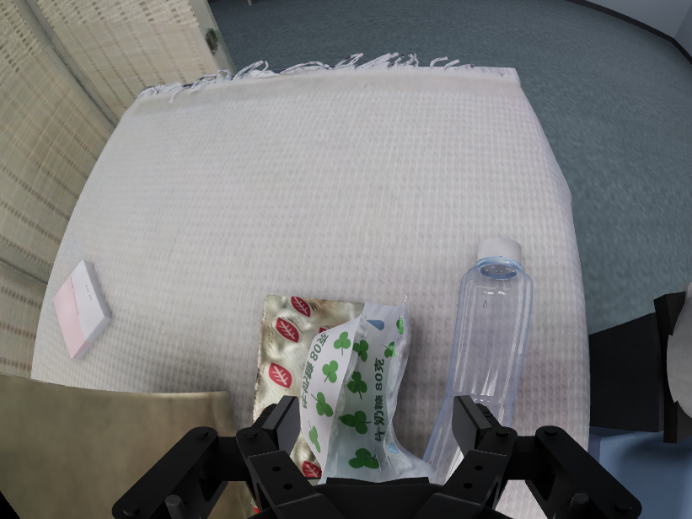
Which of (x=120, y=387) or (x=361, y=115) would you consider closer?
(x=120, y=387)

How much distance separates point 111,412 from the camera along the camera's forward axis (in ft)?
0.40

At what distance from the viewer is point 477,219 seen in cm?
29.0

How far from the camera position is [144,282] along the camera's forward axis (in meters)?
0.31

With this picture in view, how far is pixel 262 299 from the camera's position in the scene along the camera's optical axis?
0.29m

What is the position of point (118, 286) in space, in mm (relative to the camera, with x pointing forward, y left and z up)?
(312, 280, -37)

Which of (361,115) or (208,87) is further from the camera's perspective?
(208,87)

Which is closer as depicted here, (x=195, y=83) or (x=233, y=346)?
(x=233, y=346)

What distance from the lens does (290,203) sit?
324mm

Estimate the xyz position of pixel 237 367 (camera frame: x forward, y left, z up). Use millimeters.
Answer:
(265, 101, -100)

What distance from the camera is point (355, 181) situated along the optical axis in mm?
324

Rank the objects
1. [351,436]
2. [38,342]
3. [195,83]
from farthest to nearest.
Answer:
[195,83]
[38,342]
[351,436]

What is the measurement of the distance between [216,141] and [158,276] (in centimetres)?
19.4

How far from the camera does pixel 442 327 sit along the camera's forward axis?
0.842ft

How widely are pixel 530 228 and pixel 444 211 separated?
94 millimetres

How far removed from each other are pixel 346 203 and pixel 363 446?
8.98 inches

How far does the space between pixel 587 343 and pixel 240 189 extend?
1.329 feet

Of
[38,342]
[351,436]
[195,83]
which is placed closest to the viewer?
[351,436]

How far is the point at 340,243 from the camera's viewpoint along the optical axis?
29.8 centimetres

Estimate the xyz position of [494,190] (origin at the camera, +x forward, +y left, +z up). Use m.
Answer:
(0.300, -0.158, 0.072)

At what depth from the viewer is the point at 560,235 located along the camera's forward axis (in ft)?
0.89

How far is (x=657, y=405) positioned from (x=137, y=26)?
1040 millimetres

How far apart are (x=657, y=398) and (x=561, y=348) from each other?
0.16 metres
